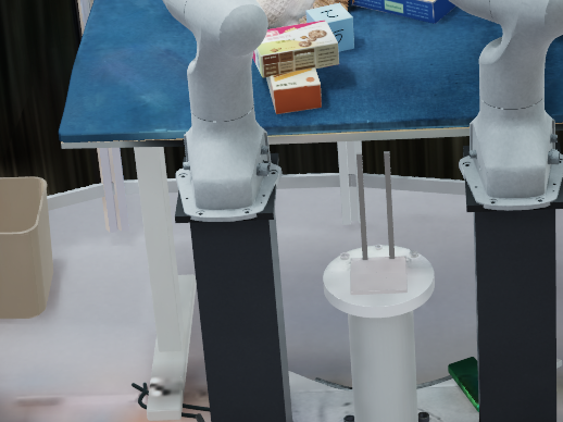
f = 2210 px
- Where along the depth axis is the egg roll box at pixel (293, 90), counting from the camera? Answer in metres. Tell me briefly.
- Roughly 4.09 meters.
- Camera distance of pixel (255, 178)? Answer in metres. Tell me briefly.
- 3.82 meters.
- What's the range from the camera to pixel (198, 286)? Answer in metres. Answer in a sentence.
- Its depth is about 3.96 meters.
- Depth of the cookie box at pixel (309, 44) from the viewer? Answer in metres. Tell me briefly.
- Maybe 4.13 meters.
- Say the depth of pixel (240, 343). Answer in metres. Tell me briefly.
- Approximately 4.02 meters.
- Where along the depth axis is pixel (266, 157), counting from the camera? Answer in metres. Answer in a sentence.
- It's roughly 3.90 meters from the lens.
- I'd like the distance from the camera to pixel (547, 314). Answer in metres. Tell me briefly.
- 3.96 meters.
